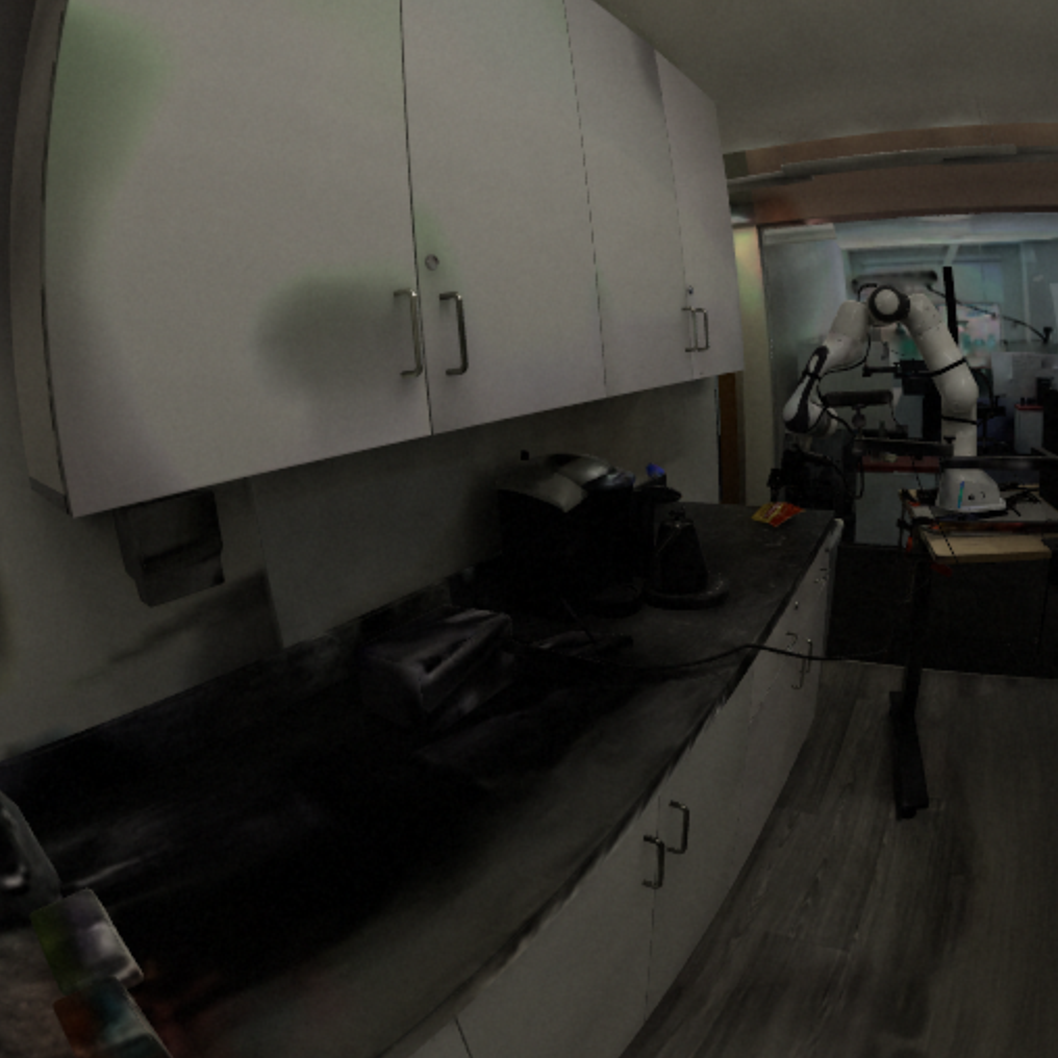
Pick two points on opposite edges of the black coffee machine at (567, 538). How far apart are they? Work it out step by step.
Physical span ≈ 35.6 cm
Opposite edges: (536, 616), (601, 459)
Apparent span = √((601 − 536)² + (616 − 459)²) = 170 px
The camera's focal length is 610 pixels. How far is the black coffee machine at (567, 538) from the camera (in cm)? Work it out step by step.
Distance = focal length × physical span ÷ apparent span = 610 × 35.6 ÷ 170 = 127.7 cm
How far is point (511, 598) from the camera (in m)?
1.319
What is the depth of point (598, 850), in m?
0.593
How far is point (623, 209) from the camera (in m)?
1.201
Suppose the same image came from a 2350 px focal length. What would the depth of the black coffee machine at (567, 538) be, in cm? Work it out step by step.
Distance = focal length × physical span ÷ apparent span = 2350 × 35.6 ÷ 170 = 492.1 cm
